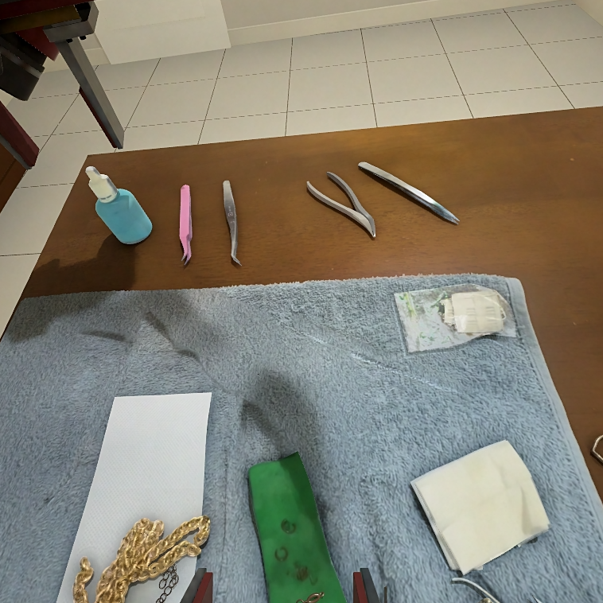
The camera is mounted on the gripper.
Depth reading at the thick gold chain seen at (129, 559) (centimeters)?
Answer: 18.1 cm
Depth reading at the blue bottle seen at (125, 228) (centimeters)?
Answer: 32.1 cm
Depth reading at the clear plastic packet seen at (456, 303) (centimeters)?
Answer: 24.1 cm
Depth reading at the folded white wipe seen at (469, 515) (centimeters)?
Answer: 17.8 cm
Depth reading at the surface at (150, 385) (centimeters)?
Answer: 24.6 cm
